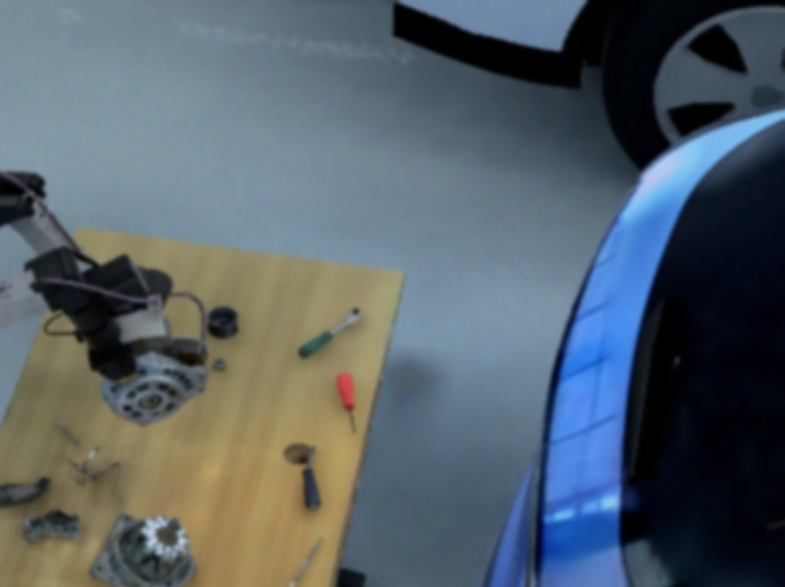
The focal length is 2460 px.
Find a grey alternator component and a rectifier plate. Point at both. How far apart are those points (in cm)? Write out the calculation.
Grey alternator component: pixel (116, 571), depth ≈ 386.0 cm
Rectifier plate: pixel (67, 525), depth ≈ 398.3 cm
Offset in the image plane ≈ 10.8 cm
Depth offset = 398.3 − 386.0 = 12.3 cm
Total distance = √(offset in the image plane² + depth offset²) = √(10.8² + 12.3²) = 16.4 cm
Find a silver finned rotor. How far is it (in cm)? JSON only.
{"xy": [154, 525], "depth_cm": 385.9}
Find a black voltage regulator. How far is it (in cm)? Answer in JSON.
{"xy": [29, 495], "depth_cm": 402.8}
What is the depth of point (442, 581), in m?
4.94
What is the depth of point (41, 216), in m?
3.97
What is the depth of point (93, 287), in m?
3.60
